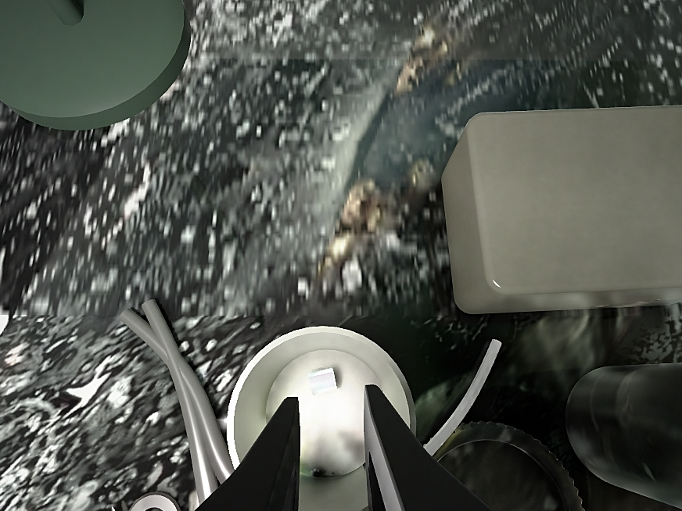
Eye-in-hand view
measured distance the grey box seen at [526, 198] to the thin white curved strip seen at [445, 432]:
10 cm
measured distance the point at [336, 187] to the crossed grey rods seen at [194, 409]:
12 cm
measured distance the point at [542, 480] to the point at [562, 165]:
13 cm
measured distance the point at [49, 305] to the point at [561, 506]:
24 cm
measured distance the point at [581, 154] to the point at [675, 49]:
14 cm
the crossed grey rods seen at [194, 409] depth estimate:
19 cm
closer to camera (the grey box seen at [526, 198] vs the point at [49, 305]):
The grey box seen at [526, 198]
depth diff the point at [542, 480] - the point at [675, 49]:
-6 cm
